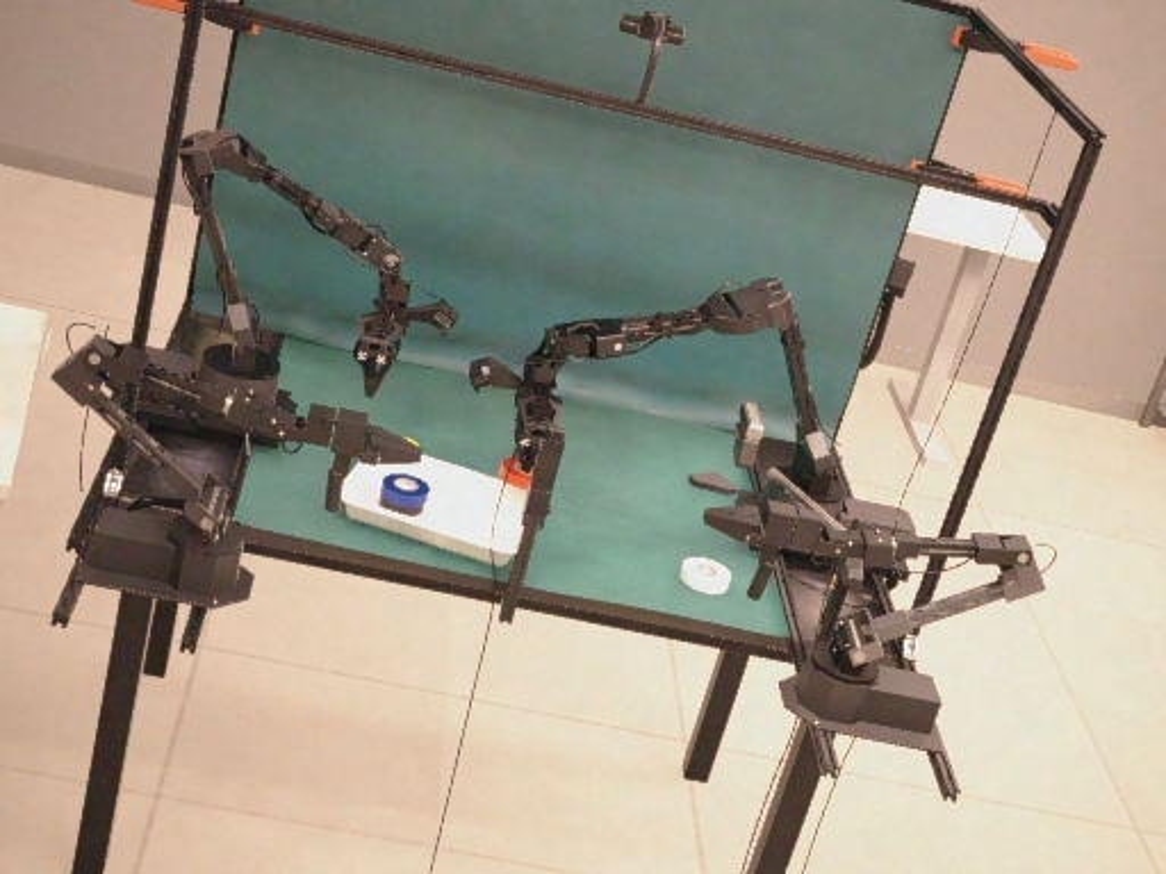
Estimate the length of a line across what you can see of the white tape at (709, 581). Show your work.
Physical size ≈ 7.7 cm
Opposite edges: (680, 567), (728, 583)
Size in the image = √((728 - 680)² + (583 - 567)²) = 51 px
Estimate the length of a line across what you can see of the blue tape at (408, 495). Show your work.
Physical size ≈ 7.6 cm
Opposite edges: (380, 490), (430, 490)
Size in the image = 430 - 380 = 50 px
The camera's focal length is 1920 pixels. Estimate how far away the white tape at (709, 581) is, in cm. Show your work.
Distance = focal length · physical size / size in the image = 1920 · 7.7 / 51 = 289.9 cm
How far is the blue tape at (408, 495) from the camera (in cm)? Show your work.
Distance = focal length · physical size / size in the image = 1920 · 7.6 / 50 = 291.8 cm
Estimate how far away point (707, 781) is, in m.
3.81
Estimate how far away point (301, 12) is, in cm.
318.1
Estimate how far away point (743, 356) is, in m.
3.48
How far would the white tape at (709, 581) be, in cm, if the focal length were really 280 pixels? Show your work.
Distance = focal length · physical size / size in the image = 280 · 7.7 / 51 = 42.3 cm
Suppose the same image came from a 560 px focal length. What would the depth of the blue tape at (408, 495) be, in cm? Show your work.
Distance = focal length · physical size / size in the image = 560 · 7.6 / 50 = 85.1 cm
